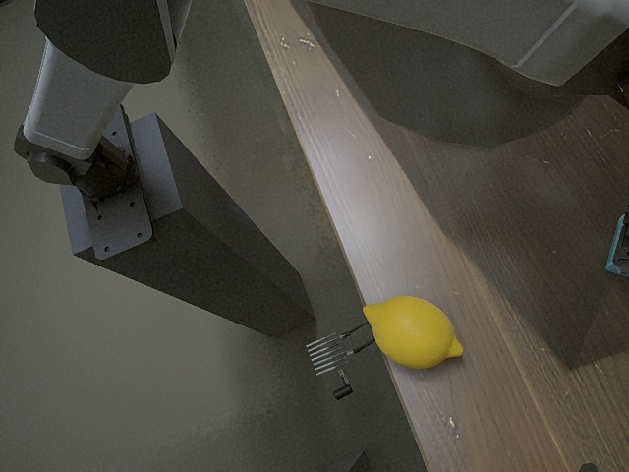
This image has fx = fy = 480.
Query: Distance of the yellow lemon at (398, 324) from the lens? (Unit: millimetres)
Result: 409
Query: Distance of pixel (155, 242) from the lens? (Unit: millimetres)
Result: 603
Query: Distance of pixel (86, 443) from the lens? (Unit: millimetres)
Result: 1372
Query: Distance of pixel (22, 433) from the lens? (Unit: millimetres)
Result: 1416
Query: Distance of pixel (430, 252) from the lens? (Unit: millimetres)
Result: 482
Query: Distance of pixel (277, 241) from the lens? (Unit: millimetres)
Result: 1457
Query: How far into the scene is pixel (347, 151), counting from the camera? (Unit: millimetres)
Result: 532
